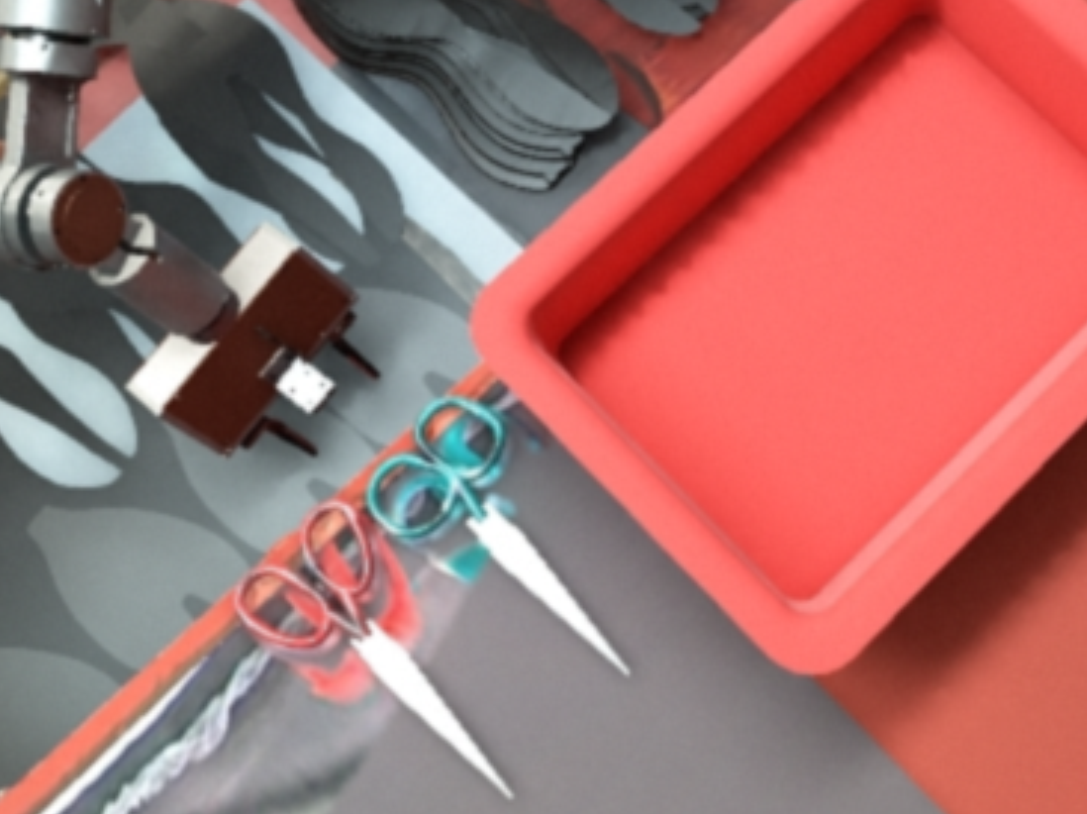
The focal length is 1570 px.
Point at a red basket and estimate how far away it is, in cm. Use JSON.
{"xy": [886, 242], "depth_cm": 91.1}
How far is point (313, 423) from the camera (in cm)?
124.8
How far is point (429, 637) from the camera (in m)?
0.866
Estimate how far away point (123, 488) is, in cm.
123.8
